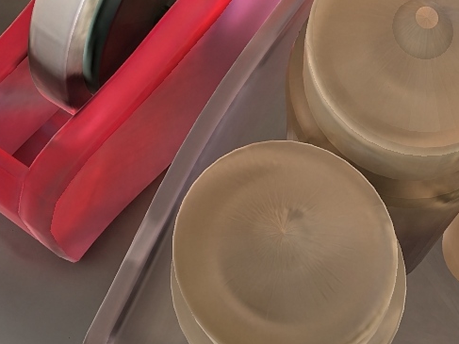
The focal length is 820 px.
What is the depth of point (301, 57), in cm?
22.9
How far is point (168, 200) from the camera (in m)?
0.250
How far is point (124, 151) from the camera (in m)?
0.334
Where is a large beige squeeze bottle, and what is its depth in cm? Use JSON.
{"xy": [301, 302], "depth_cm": 18.6}
